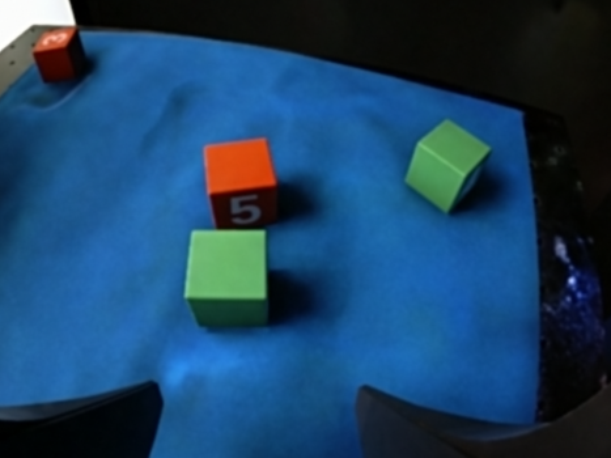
the green cube at x=215, y=283 left/right of gripper:
left
in-plane offset from the tool axis to the red cube at x=241, y=196:
1.0 centimetres left, then 3.0 centimetres up
the spot at pixel x=455, y=255 horizontal side vs hand:
right
fingertip line-up move for the spot at pixel x=280, y=247:
0.7 centimetres right, then 0.3 centimetres up
the spot at pixel x=441, y=385 fingertip range:
8.1 centimetres
the green cube at x=215, y=283 offset from fingertips along pointing direction:
3.9 centimetres
